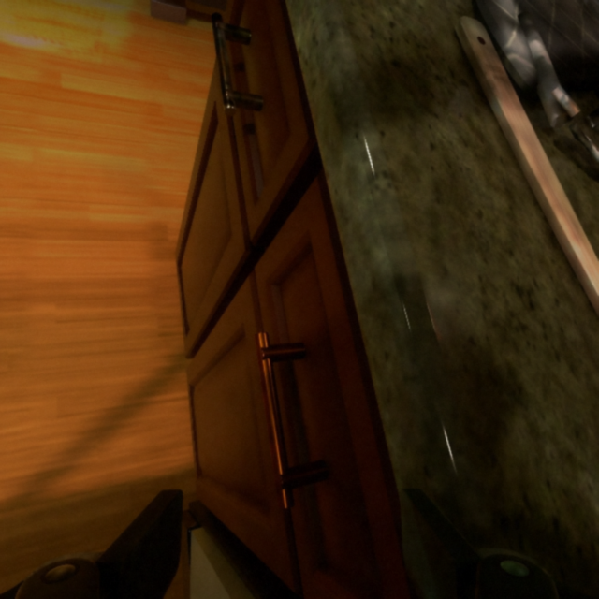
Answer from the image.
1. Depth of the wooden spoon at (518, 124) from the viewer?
Its depth is about 7.9in.
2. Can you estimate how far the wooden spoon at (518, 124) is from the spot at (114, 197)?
About 43.1in.
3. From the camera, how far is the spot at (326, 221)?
It's about 8.7in away.
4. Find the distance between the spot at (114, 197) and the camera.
I'd estimate 41.6in.
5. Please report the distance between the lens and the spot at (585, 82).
Roughly 9.9in from the viewpoint.
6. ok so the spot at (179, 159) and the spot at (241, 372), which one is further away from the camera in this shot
The spot at (179, 159) is the more distant one.
